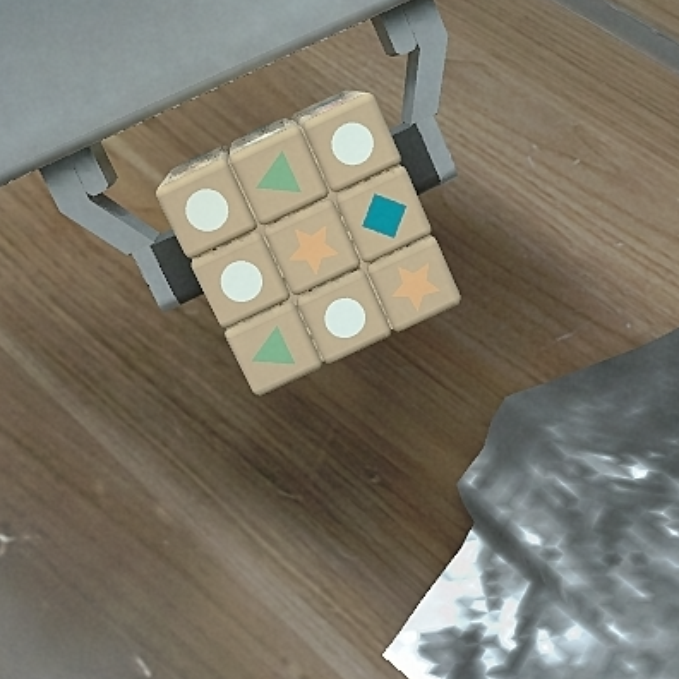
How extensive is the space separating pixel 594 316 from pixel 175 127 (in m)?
0.226

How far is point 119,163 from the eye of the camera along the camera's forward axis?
528mm

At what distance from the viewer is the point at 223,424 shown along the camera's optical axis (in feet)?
1.494

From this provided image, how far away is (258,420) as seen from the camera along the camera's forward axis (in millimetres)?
456

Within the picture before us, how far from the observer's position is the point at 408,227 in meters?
0.257

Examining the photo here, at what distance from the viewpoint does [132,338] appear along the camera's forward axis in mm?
477

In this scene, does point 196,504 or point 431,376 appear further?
point 431,376

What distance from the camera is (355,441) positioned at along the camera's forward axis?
0.451 metres

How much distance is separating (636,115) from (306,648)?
31.6cm

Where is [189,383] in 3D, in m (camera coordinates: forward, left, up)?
(0.465, 0.064, -0.019)

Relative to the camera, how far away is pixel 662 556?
423 mm

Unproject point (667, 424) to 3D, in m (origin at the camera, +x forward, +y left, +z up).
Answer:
(0.446, -0.137, -0.035)

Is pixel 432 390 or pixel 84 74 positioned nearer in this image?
pixel 84 74

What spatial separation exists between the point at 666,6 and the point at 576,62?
0.233 feet

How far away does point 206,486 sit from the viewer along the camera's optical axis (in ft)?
1.447

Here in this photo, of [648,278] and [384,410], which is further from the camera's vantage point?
[648,278]

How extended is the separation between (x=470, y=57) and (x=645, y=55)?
0.309ft
